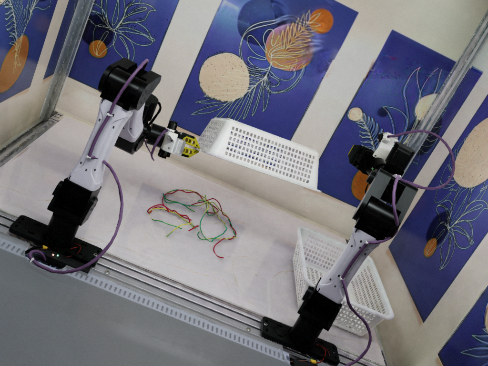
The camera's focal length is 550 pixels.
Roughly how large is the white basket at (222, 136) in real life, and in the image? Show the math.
Actual size: about 34.1 cm
Opposite edges: (203, 131), (318, 170)
Size in the image = sqrt((318 - 203)^2 + (170 - 131)^2) = 121 px
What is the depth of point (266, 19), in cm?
179.8
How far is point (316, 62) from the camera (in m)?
1.844
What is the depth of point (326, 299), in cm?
124.4
